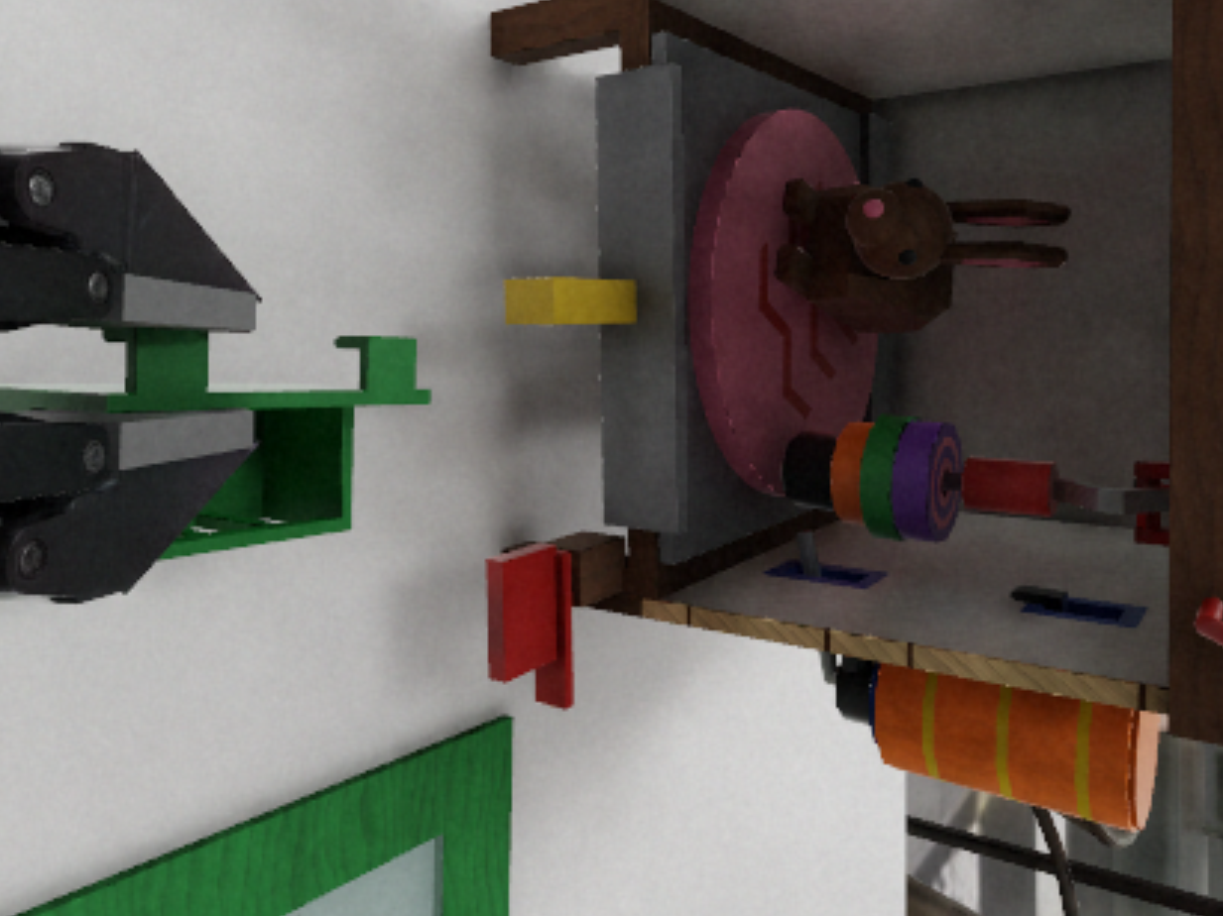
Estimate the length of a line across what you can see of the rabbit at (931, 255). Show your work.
Physical span ≈ 8.5 cm
Edge pixels: (776, 255), (1067, 255)
Span in pixels = 1067 - 776 = 291 px
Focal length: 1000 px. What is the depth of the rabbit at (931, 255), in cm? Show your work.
Distance from the camera = focal length * physical span / span in pixels = 1000 * 8.5 / 291 = 29.2 cm
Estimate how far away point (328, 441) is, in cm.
21.2
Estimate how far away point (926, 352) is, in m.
0.412
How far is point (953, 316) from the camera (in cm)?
40.5
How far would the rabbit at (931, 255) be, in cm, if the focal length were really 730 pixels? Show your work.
Distance from the camera = focal length * physical span / span in pixels = 730 * 8.5 / 291 = 21.3 cm
